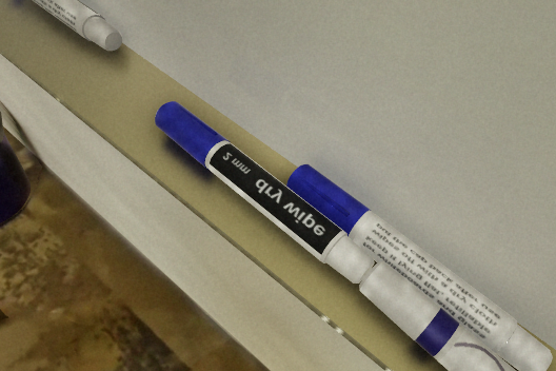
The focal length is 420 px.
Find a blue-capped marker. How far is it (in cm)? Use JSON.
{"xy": [221, 155], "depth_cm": 20.9}
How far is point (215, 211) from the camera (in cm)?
21.1
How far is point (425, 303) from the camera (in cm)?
17.5
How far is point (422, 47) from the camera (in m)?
0.134
